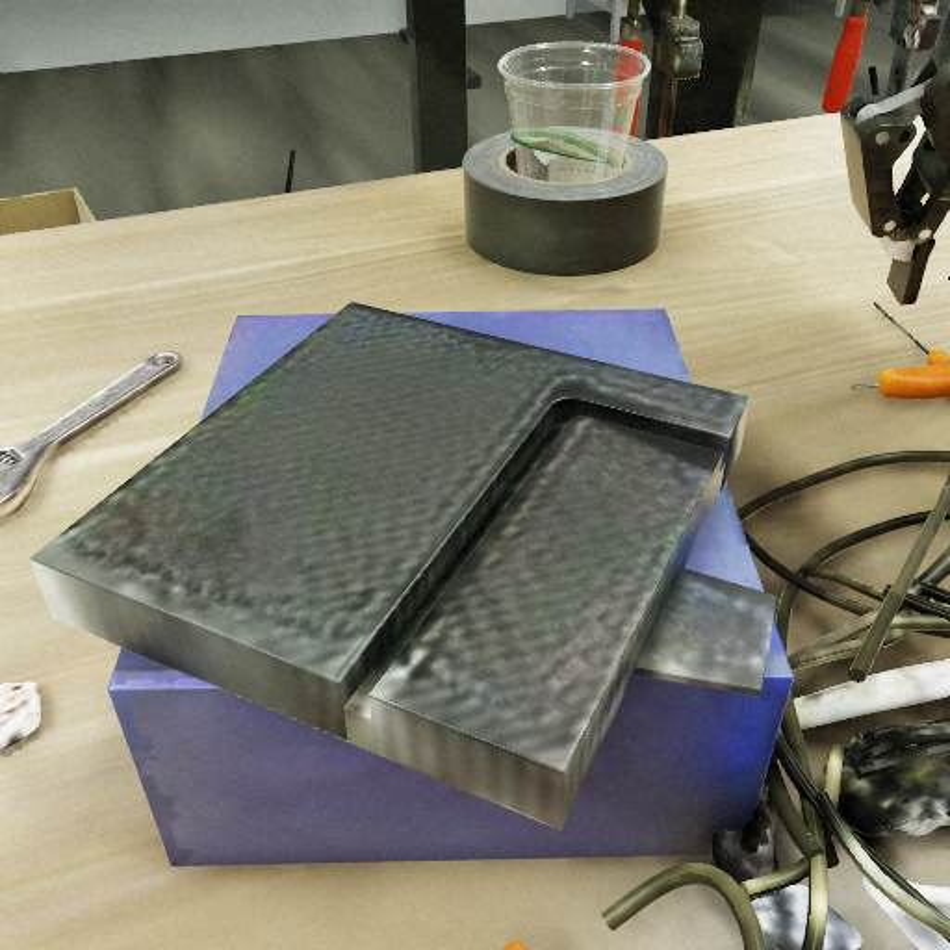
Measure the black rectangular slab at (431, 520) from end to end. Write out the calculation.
Physical span ≈ 17.3 cm
Endpoints: (198, 423), (766, 660)
Apparent span = sqrt((766 - 198)^2 + (660 - 423)^2) = 615 px
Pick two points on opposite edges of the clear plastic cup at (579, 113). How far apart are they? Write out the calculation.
Physical span ≈ 7.4 cm
Endpoints: (508, 113), (634, 113)
Apparent span = 634 - 508 = 126 px
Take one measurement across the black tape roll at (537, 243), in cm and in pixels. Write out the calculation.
Physical span ≈ 12.2 cm
Endpoints: (463, 202), (663, 208)
Apparent span = sqrt((663 - 463)^2 + (208 - 202)^2) = 200 px
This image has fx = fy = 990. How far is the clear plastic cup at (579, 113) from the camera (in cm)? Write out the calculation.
Depth = focal length * physical span / apparent span = 990 * 7.4 / 126 = 58.1 cm
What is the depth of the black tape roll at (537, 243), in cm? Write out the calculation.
Depth = focal length * physical span / apparent span = 990 * 12.2 / 200 = 60.4 cm
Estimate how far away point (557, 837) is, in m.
0.286
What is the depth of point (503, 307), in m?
0.567
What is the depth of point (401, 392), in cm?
30.9
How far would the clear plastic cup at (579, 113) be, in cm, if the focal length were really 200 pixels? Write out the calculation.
Depth = focal length * physical span / apparent span = 200 * 7.4 / 126 = 11.7 cm
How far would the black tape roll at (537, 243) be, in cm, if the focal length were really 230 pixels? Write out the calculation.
Depth = focal length * physical span / apparent span = 230 * 12.2 / 200 = 14.0 cm
